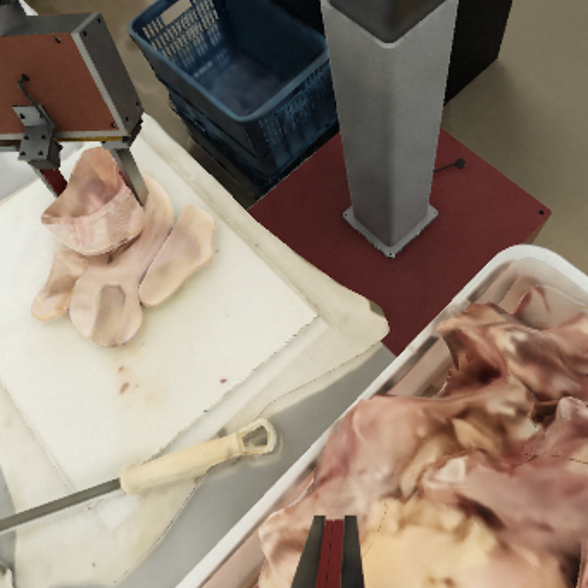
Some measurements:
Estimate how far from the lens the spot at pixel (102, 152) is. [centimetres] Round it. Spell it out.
fifty-four centimetres
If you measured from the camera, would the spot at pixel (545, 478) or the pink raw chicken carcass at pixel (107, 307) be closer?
the spot at pixel (545, 478)
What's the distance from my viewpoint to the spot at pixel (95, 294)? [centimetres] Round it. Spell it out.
forty-nine centimetres
